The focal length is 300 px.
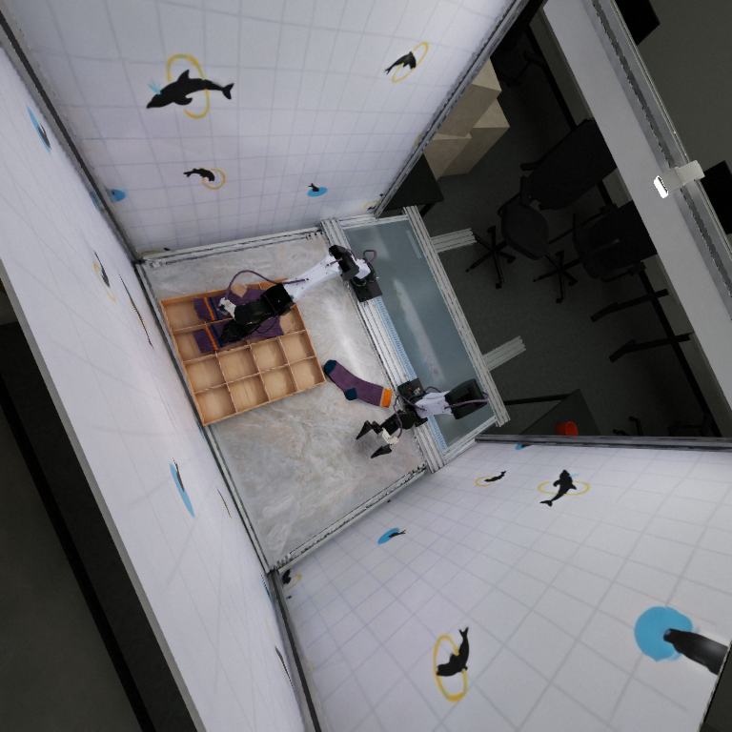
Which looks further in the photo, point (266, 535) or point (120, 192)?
point (266, 535)

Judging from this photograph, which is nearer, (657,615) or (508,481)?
(657,615)

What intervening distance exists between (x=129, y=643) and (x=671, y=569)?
2070mm

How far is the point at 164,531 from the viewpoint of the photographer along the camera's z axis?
0.905 feet

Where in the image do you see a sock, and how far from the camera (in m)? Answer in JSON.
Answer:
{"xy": [336, 371], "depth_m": 1.244}

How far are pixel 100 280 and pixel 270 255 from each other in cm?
82.5

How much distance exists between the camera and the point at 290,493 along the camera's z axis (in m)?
1.096

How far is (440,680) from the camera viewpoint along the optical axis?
1.695 feet

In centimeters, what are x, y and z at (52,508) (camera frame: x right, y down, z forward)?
(-140.0, 63.7, 135.8)

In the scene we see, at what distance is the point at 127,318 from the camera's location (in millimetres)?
567

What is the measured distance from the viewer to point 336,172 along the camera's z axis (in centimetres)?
111.9

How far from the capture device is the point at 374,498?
1231mm

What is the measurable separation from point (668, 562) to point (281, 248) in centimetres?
142.8

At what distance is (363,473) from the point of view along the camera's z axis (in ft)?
4.004

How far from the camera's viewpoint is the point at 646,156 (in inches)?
26.37

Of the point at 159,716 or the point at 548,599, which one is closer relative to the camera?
the point at 548,599

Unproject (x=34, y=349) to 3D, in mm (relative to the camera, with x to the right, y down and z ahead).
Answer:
(-218, -11, 200)

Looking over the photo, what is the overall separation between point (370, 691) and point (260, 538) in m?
0.605
